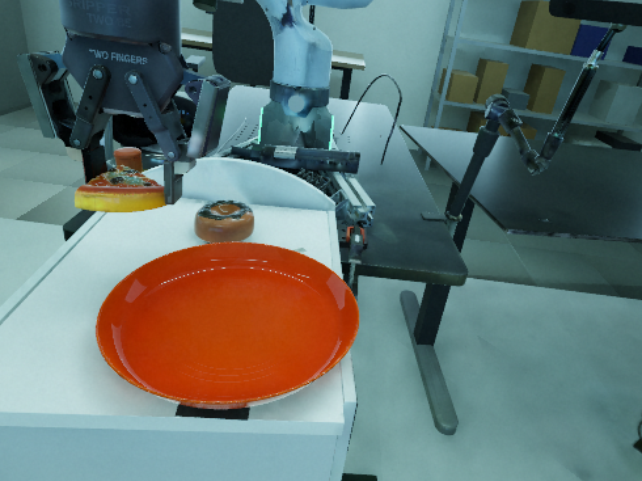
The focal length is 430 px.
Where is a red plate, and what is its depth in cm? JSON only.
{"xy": [174, 312], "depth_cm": 33.1}
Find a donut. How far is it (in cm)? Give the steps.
Position in the image: (212, 220)
Opposite edges: (193, 221), (253, 221)
Span in the image = 253 - 193 = 60 px
True span ~ 5.8 cm
Distance = focal length * true span / span in the image = 430 * 5.8 / 60 = 41.6 cm
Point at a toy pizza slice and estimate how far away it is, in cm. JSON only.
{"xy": [126, 189], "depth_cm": 32.8}
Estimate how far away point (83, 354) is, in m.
0.29
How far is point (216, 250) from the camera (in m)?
0.39
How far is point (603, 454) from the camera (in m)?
1.25
